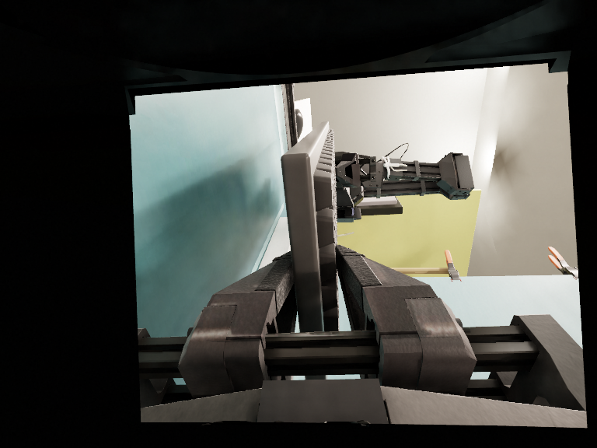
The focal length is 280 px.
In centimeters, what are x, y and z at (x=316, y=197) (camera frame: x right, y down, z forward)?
(0.8, -1.2, 12.8)

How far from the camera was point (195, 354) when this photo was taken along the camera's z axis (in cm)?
8.6

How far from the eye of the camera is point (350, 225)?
176.3 cm

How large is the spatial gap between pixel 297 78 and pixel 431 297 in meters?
0.10

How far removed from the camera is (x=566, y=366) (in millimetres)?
78

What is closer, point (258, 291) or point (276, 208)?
point (258, 291)

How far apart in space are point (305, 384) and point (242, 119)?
0.39m

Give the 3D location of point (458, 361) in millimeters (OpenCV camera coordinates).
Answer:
(45, 39, 80)

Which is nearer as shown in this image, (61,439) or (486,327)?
(61,439)

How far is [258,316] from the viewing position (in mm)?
94

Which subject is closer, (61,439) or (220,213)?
(61,439)

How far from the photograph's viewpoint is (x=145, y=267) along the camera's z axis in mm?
184

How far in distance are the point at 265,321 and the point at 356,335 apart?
3.1cm

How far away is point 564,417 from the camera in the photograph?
6.5 centimetres

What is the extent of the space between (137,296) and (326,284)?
119 mm

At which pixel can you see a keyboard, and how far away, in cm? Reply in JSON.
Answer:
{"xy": [303, 178], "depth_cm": 11.4}

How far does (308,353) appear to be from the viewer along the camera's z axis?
0.298 ft

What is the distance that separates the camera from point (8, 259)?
0.054ft
